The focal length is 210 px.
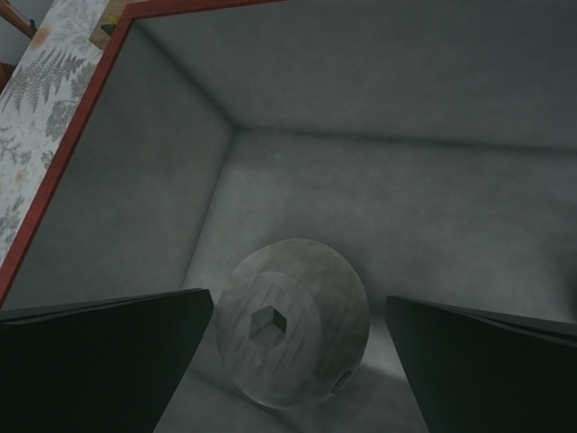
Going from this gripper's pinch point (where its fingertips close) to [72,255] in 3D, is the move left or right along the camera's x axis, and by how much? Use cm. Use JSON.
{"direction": "left", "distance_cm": 8.5}

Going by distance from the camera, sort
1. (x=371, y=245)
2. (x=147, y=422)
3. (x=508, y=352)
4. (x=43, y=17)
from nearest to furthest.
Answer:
(x=508, y=352)
(x=147, y=422)
(x=371, y=245)
(x=43, y=17)

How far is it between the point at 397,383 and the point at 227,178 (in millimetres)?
146

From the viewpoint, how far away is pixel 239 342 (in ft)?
0.216

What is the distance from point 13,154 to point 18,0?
0.289 meters

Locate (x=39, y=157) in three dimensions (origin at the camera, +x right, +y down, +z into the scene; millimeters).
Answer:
(-264, -64, 259)

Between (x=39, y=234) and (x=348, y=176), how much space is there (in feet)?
0.417

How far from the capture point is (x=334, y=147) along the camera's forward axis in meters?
0.122

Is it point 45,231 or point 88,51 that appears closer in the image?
point 45,231

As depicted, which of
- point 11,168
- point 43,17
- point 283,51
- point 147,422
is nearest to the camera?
point 147,422

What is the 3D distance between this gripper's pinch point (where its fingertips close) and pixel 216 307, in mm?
69

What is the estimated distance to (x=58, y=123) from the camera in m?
0.262

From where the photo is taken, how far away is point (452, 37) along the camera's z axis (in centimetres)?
5.6

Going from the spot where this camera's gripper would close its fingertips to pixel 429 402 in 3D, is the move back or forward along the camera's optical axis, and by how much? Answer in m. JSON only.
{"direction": "back", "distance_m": 0.031}

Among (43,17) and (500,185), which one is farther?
(43,17)

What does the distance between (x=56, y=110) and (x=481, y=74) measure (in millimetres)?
393

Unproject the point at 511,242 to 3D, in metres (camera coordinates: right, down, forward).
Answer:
(0.100, 0.011, 0.081)

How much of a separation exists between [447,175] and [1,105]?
523 millimetres

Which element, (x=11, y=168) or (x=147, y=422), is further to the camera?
(x=11, y=168)

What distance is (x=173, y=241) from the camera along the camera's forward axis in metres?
0.128

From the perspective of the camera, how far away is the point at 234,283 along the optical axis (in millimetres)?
72

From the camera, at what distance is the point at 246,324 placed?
2.60 inches

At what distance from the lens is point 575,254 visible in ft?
0.236

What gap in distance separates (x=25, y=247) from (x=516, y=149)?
0.658 feet

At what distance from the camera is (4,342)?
33 mm

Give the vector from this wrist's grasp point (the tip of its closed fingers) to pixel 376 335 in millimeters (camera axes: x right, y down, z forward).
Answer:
(39, 28, 12)

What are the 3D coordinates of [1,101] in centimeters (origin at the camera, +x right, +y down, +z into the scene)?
(-37.7, -15.4, 32.7)
